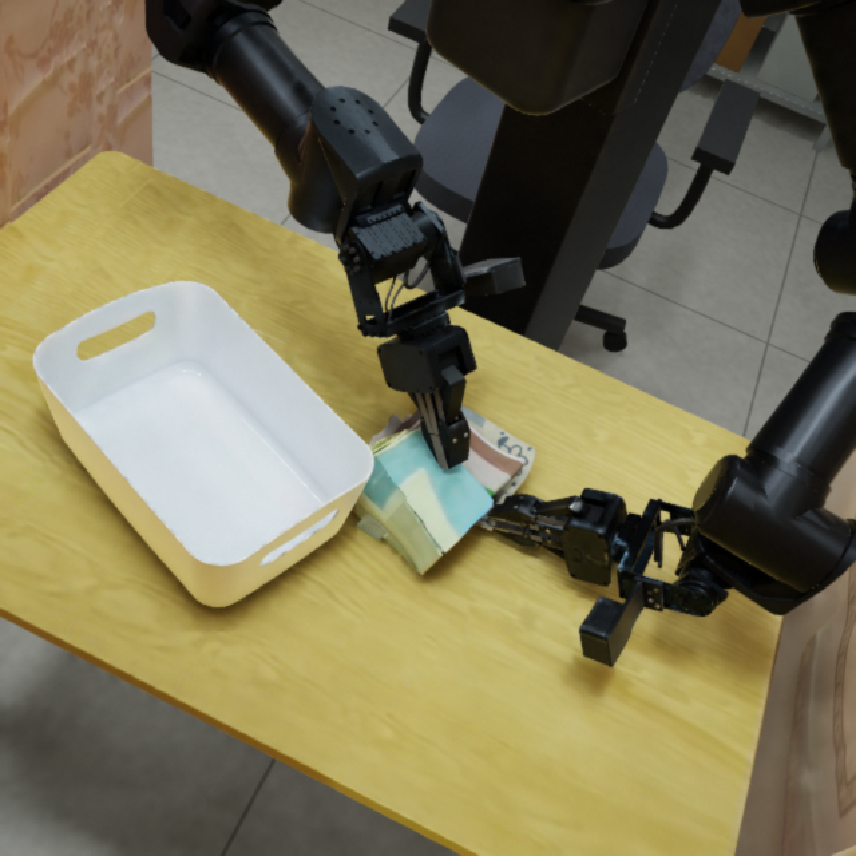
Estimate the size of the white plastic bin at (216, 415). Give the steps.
True span ≈ 31.9 cm
Opposite edges: (97, 307), (308, 553)
Span in pixels = √((308 − 97)² + (553 − 307)²) = 324 px
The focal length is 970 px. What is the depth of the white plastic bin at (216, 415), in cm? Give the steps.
Depth = focal length × true span / span in pixels = 970 × 31.9 / 324 = 95.5 cm
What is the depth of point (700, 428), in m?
1.19
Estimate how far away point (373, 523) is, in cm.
98.6
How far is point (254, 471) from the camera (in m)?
1.01
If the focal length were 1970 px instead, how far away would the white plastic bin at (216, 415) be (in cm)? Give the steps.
Depth = focal length × true span / span in pixels = 1970 × 31.9 / 324 = 194.0 cm
